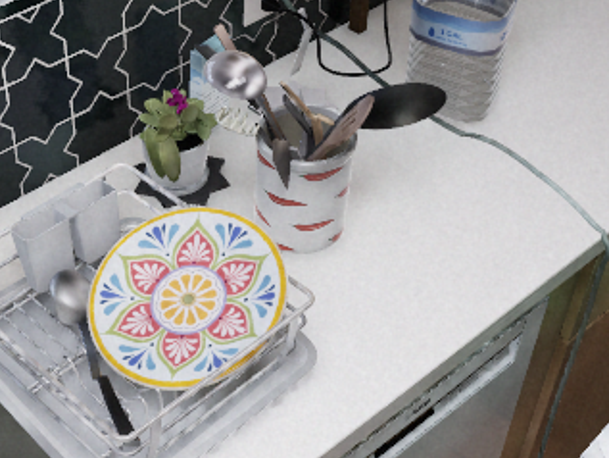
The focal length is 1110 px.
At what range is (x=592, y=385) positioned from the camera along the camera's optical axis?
213.0 centimetres

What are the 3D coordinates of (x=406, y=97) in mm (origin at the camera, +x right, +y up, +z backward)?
(130, 170, -1483)

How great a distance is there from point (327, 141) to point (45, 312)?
45.1 centimetres

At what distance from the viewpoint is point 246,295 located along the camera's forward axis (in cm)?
141.1

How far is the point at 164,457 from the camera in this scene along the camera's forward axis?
1345 millimetres

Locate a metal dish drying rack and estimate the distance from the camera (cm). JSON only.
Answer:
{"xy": [58, 385], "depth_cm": 125.6}

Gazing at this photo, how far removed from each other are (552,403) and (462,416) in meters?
0.353

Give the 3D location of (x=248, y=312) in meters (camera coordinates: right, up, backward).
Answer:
(-0.070, -0.105, -1.395)

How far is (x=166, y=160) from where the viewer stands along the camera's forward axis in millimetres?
1596

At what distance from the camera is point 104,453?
1.317 meters

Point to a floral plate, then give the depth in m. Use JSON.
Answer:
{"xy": [214, 262], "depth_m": 1.445}

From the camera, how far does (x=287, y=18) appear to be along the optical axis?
76.47 inches

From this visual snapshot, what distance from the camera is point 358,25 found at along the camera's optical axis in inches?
80.37

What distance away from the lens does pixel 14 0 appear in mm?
1478

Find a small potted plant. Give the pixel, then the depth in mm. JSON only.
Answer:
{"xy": [179, 149], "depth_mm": 1653}

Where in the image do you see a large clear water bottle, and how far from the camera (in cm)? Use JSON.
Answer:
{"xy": [475, 25], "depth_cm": 174.8}
